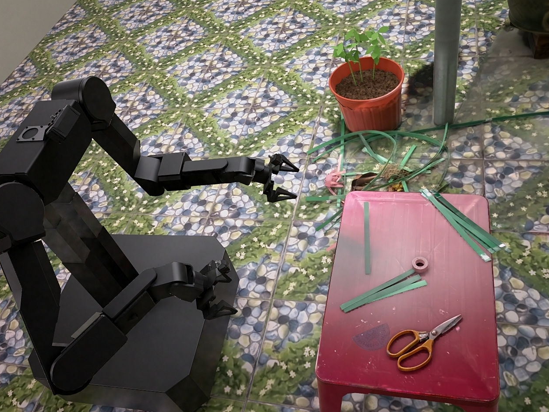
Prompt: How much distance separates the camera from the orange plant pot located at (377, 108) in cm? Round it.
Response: It's about 230 cm away.

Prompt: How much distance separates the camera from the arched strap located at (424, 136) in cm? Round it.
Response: It's about 236 cm away.

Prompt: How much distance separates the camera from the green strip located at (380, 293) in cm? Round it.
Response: It's about 134 cm away.

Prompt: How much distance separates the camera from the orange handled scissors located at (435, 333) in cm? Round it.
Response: It's about 123 cm away.

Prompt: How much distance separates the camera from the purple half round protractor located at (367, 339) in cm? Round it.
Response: It's about 126 cm away.

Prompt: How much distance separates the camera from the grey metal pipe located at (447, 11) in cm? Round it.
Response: It's about 198 cm away.

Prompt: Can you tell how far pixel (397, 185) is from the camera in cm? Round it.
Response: Its depth is about 222 cm.

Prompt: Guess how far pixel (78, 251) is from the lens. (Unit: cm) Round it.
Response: Maybe 146 cm.

